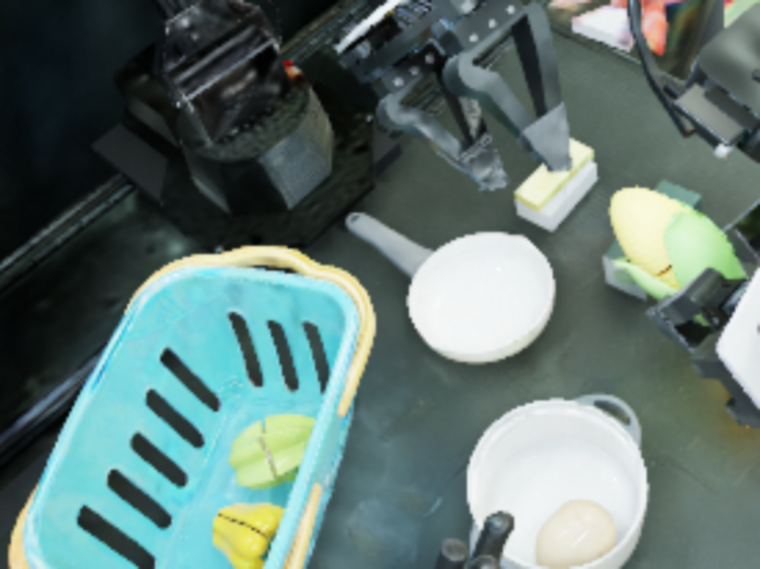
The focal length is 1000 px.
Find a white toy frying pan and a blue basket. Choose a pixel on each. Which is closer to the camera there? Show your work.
White toy frying pan: at (512, 283), depth ≈ 82.5 cm
Blue basket: at (53, 545), depth ≈ 63.8 cm
Compare the depths: 63.8 < 82.5
Answer: blue basket
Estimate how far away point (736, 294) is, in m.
0.41
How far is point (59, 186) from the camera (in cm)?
103.2
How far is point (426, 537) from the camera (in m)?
0.70
